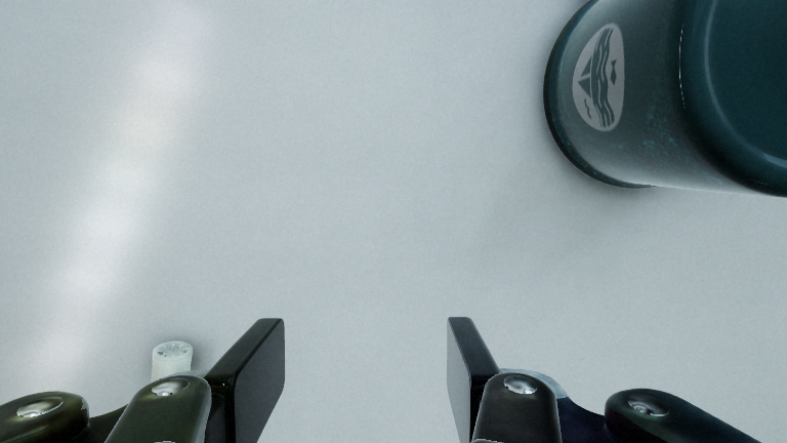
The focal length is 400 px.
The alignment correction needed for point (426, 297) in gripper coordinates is 2.7 centimeters to the right and 1.9 centimeters down.
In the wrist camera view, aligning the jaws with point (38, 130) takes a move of 18.0 centimeters to the left and 7.4 centimeters up.
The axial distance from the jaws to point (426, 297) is 11.1 centimeters.
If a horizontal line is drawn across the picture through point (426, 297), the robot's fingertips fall below it.
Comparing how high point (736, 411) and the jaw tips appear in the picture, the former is lower.
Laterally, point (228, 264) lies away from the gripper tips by 8.5 centimeters to the left.
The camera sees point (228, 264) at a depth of 22.5 centimeters.
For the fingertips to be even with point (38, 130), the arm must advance 10.3 centimeters.
